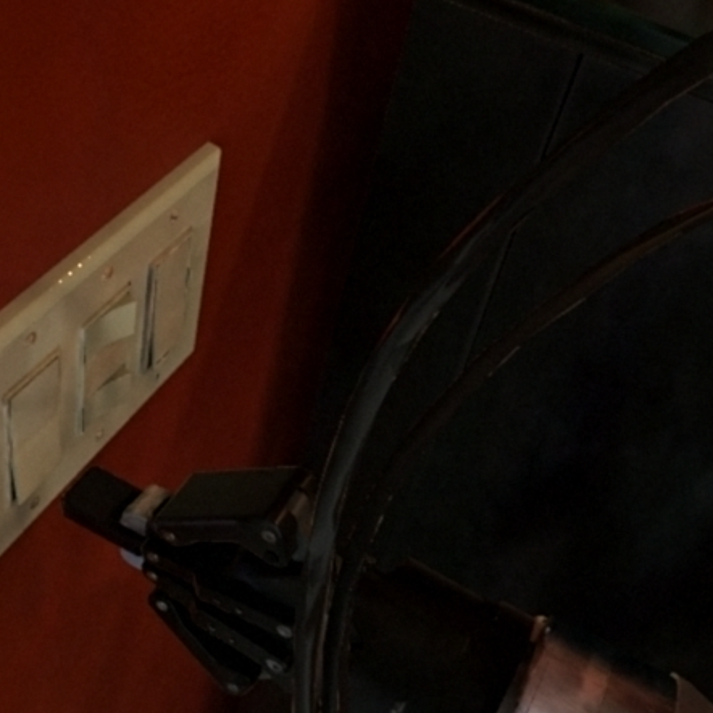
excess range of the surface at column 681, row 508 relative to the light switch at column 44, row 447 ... 8.3 inches
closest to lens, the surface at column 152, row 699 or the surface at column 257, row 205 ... the surface at column 257, row 205
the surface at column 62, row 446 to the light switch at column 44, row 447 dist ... 0.9 inches
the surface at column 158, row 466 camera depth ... 22.0 inches
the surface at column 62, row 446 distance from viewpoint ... 16.1 inches
